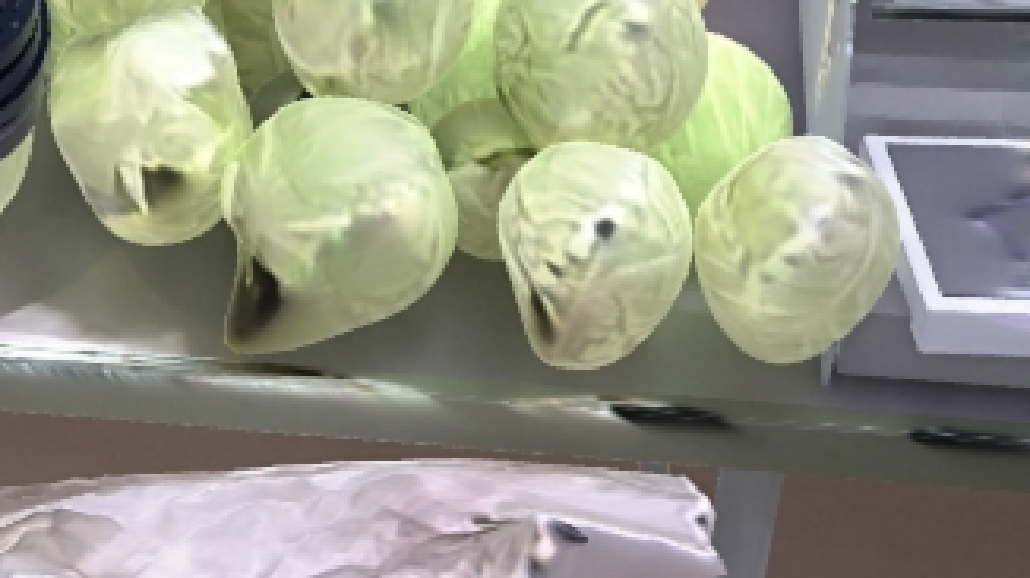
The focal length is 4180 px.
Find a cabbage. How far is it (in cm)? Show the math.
Location: (146, 165)
Edge pixels: (125, 25), (182, 242)
Span in the image = √((182 − 125)² + (242 − 25)²) = 224 px
True span ≈ 13.4 cm
Distance from the camera = focal length × true span ÷ span in the image = 4180 × 13.4 ÷ 224 = 250.1 cm
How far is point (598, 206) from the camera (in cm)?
237.9
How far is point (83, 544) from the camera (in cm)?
241.7
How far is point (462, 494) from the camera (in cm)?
237.1
